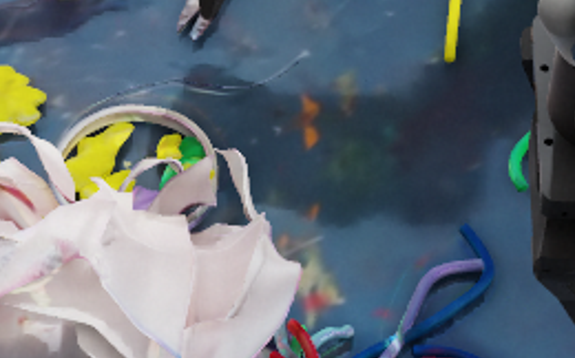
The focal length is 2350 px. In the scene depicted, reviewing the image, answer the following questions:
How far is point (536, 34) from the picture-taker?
103.7 centimetres

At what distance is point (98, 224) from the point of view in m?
1.148

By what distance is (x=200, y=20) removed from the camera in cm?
133.4

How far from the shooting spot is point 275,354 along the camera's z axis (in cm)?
117.6

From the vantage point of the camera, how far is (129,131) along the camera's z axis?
1.285 metres

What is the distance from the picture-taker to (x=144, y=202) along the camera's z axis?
4.118 feet

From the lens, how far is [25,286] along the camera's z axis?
116.4cm

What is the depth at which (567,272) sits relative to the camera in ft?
3.268
